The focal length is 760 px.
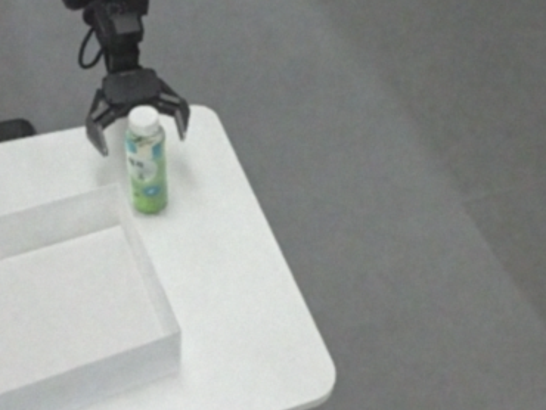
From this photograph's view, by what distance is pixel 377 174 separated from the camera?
7.649ft

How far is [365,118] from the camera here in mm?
2495

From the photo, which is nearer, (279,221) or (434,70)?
(279,221)

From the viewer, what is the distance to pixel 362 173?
91.79 inches

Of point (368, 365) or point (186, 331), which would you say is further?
point (368, 365)

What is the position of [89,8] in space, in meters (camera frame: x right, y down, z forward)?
(-0.271, -0.291, 1.117)

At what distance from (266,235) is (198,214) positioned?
0.109 metres

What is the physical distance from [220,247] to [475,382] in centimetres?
102.5

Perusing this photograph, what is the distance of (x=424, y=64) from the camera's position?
270.5cm

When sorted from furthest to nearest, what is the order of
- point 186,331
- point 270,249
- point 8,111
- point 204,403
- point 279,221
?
1. point 8,111
2. point 279,221
3. point 270,249
4. point 186,331
5. point 204,403

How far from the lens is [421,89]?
8.570 ft

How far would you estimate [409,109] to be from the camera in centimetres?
253.8

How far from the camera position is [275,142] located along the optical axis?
2.396 metres

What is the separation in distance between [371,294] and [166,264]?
103.8 cm

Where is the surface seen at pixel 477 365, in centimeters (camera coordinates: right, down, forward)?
(51.1, 39.9, 192.2)

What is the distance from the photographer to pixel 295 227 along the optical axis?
2.175m

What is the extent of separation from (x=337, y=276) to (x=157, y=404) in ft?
3.785
